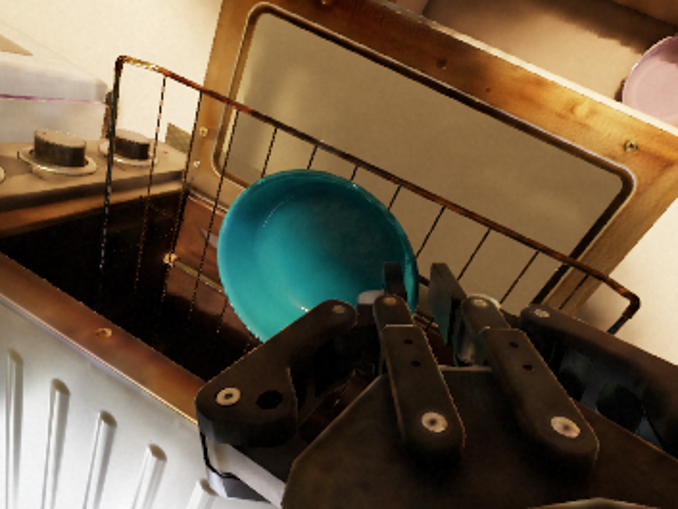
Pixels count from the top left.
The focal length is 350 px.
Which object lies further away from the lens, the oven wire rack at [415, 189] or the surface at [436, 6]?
The surface at [436, 6]
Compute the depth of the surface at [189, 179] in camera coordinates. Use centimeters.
33.0 centimeters
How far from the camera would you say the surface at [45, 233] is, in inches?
8.7 inches
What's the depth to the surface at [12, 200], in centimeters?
20.7 centimeters
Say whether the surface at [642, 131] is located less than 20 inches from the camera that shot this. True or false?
True
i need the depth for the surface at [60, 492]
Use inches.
8.1 inches
